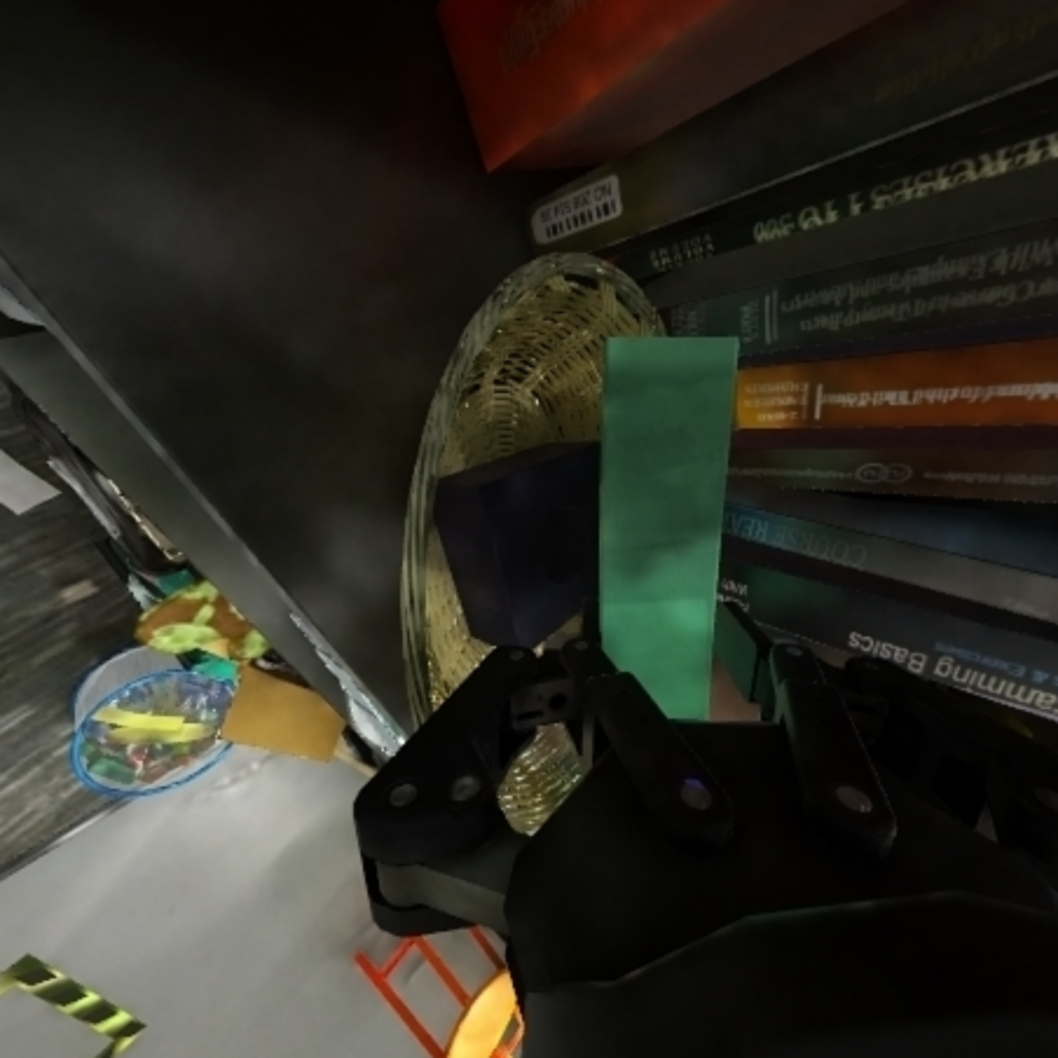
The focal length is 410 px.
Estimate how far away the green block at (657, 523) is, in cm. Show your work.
Physical size ≈ 3.7 cm
Opposite edges: (599, 519), (720, 529)
Size in the image = √((720 − 599)² + (529 − 519)²) = 121 px
Depth = focal length × physical size ÷ size in the image = 410 × 3.7 ÷ 121 = 12.5 cm
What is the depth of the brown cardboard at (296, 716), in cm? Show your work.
Physical size ≈ 19.1 cm
Opposite edges: (231, 697), (341, 729)
Size in the image = √((341 − 231)² + (729 − 697)²) = 115 px
Depth = focal length × physical size ÷ size in the image = 410 × 19.1 ÷ 115 = 68.1 cm
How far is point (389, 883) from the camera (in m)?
0.068
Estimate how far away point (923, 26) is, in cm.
10.0
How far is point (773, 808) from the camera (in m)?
0.071
